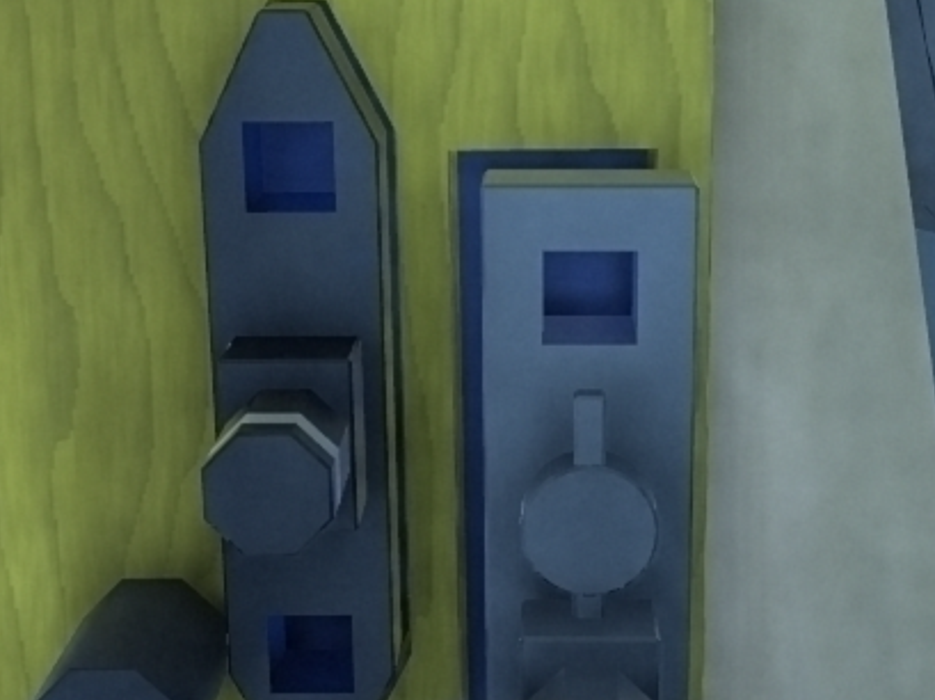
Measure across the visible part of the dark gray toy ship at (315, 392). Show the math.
Actual size ~ 1.5 cm
Edge pixels: (213, 396), (392, 390)
Size in pixels = sqrt((392 - 213)**2 + (396 - 390)**2) = 179 px
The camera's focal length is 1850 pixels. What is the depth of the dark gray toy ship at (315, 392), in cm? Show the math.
Depth = focal length * actual size / size in pixels = 1850 * 1.5 / 179 = 15.5 cm
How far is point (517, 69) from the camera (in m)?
0.158
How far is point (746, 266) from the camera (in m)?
0.171
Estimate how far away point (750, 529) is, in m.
0.178
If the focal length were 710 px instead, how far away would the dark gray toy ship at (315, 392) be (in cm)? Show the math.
Depth = focal length * actual size / size in pixels = 710 * 1.5 / 179 = 5.9 cm
